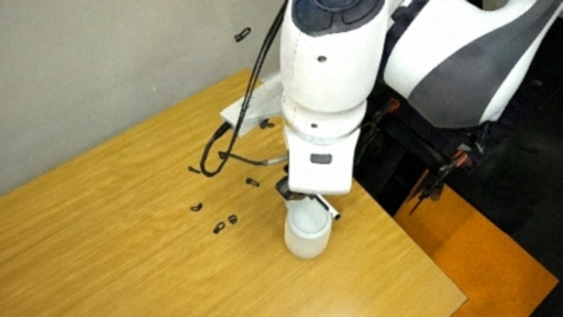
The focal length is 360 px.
The image puts the marker at (x=329, y=207) at a depth of 54.8 cm.
The camera depth at the surface at (x=512, y=167) is 85.9 cm.
Comparing the surface at (x=169, y=65) and the surface at (x=525, y=51), the smaller distance from the camera belongs to the surface at (x=525, y=51).
The distance from the camera to the surface at (x=24, y=164) is 93.5 cm.
The marker at (x=329, y=207) lies at a distance from the surface at (x=300, y=9) of about 34.6 cm.
Of the surface at (x=490, y=68) and the surface at (x=424, y=313), the one in front from the camera's view is the surface at (x=490, y=68).
